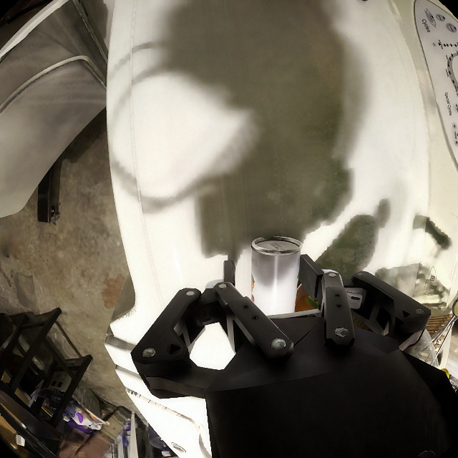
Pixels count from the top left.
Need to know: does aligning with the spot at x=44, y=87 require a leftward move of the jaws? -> Yep.
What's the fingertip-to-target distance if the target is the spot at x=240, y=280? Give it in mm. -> 32 mm.
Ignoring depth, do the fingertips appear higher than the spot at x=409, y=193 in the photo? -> Nope.
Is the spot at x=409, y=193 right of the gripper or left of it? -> Right.
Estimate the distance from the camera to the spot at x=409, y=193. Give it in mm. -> 235 mm.
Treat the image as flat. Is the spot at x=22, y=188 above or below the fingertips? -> Above.
